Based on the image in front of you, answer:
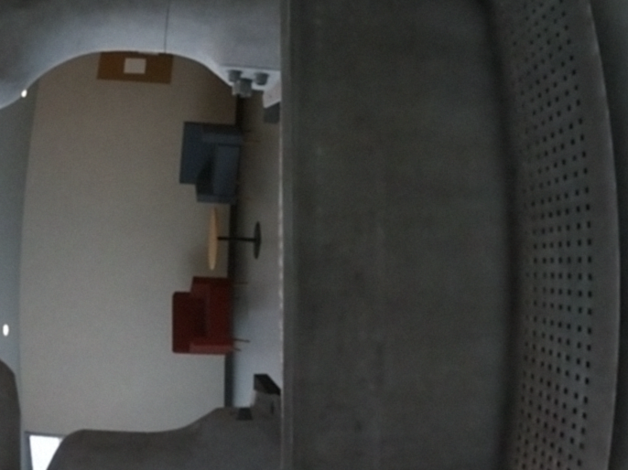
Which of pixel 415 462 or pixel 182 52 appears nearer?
pixel 415 462

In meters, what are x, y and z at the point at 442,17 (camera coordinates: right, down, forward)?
(0.053, -0.088, 0.181)

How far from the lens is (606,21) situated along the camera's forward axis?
135 millimetres

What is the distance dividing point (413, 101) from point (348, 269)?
6.8cm

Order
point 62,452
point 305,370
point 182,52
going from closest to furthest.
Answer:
1. point 305,370
2. point 62,452
3. point 182,52

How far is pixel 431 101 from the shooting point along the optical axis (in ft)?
0.585

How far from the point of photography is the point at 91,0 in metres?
0.390

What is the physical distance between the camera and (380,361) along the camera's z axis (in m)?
0.171

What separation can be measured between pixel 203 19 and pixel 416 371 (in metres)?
0.391

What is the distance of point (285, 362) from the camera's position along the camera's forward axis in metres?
0.108

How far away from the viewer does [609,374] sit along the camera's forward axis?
4.67 inches

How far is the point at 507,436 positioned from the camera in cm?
17.2

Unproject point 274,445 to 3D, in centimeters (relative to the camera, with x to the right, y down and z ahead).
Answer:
(-3.7, 20.3, 43.8)

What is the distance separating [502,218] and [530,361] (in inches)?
2.18

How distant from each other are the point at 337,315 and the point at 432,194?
56 millimetres

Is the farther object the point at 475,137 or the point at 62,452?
the point at 62,452

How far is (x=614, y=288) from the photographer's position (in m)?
0.119
